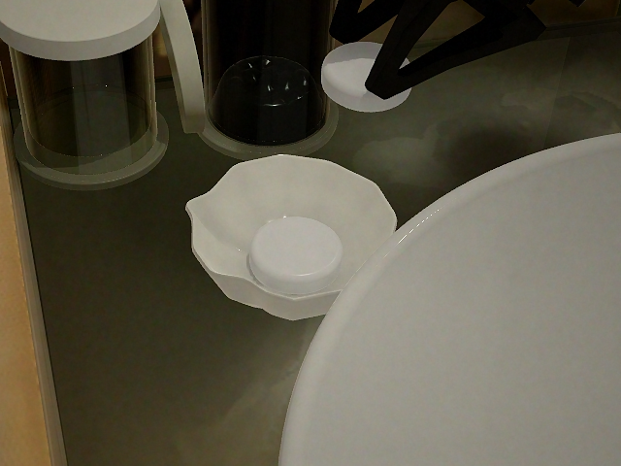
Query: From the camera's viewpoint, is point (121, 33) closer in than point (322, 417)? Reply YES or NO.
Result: NO
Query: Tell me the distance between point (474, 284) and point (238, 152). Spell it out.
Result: one hundred fifty-four millimetres
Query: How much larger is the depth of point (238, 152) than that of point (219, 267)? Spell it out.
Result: ninety millimetres
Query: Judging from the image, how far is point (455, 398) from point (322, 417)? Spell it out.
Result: one hundred two millimetres
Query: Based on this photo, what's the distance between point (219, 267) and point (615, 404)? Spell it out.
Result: two hundred ten millimetres
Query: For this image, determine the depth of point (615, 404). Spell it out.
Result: five hundred twenty-four millimetres
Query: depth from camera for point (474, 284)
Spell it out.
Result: four hundred ninety-four millimetres
